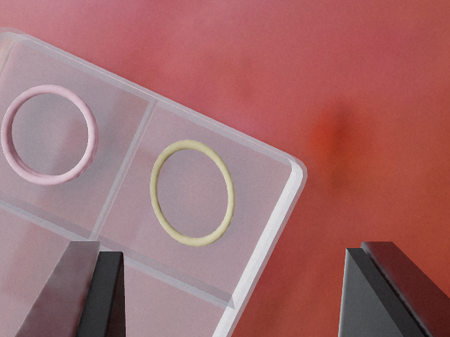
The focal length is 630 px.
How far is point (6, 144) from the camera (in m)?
0.130
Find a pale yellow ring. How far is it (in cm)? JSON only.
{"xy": [180, 145], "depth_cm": 13.1}
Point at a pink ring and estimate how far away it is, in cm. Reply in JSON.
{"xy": [50, 182], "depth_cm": 13.1}
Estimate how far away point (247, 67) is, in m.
0.133
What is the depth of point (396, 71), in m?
0.132
